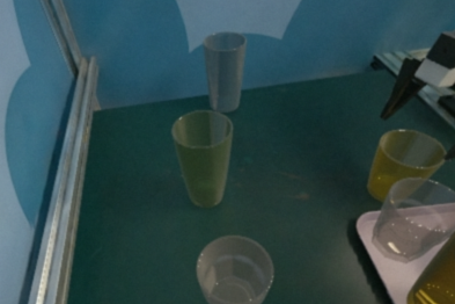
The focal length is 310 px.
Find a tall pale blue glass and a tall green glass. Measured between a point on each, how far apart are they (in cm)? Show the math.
Tall pale blue glass: pixel (222, 89), depth ≈ 62.7 cm
Tall green glass: pixel (210, 165), depth ≈ 41.9 cm
Gap across the image ≈ 17.8 cm
Depth gap = 62.7 - 41.9 = 20.8 cm
Straight-line distance = sqrt(gap across the image^2 + depth gap^2) = sqrt(17.8^2 + 20.8^2) = 27.4 cm
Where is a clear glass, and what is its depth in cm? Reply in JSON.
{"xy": [405, 238], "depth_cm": 37.5}
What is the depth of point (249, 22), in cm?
68.4
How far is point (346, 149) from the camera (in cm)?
57.4
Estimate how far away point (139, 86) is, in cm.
76.7
